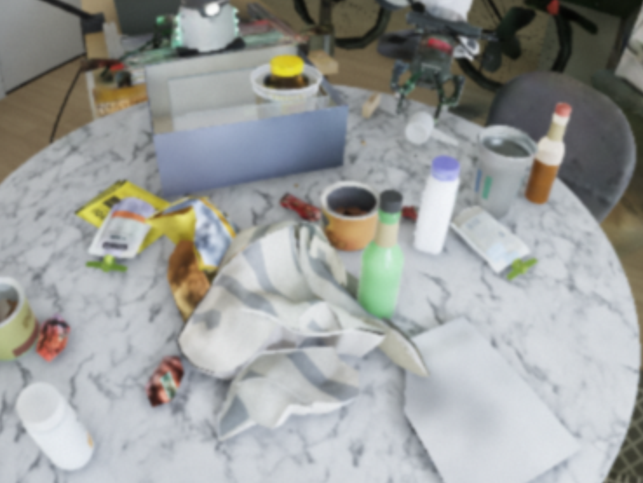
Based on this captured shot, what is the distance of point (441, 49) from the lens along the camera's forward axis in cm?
92.8

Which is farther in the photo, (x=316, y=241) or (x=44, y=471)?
(x=316, y=241)

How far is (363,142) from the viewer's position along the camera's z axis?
36.95 inches

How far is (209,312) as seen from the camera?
22.87 inches

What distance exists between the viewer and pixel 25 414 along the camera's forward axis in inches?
16.27

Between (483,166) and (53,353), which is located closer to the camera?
(53,353)

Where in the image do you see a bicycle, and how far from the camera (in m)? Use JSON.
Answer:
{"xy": [507, 42], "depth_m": 2.532}

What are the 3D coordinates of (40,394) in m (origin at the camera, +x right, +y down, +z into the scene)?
(-0.260, 0.147, 0.430)

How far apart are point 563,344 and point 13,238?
796 mm

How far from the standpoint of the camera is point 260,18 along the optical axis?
1.436m

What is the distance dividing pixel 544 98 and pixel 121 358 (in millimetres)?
1087

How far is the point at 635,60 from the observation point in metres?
1.764

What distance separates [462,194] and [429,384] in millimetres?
385

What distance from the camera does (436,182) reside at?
66.1 centimetres

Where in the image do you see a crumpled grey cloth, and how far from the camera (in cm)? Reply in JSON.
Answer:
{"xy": [251, 323], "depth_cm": 56.0}

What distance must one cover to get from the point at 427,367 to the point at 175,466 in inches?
11.47

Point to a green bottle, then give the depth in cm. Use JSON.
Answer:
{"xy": [385, 255], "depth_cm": 56.8}

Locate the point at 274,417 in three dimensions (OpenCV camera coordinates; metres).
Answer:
(-0.049, 0.178, 0.511)

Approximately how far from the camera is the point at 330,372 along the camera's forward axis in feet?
1.798

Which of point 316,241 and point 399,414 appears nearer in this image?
point 399,414
